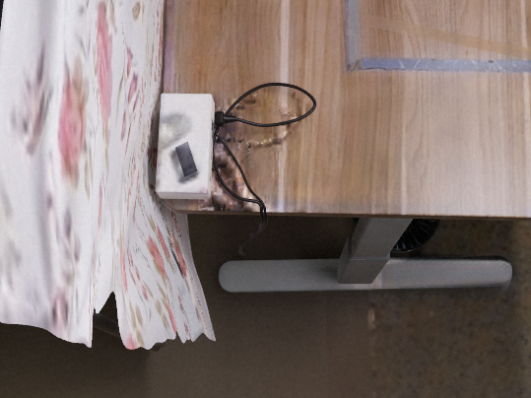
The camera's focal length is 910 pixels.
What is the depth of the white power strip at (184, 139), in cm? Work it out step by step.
True span ≈ 14.4 cm
Opposite edges: (182, 198), (187, 93)
Span in pixels = √((187 - 182)² + (198 - 93)²) = 105 px
Distance from the camera = focal length · true span / span in pixels = 910 · 14.4 / 105 = 124.8 cm
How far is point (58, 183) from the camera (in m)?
0.480
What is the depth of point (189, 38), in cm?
131.0
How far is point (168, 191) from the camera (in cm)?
121.6
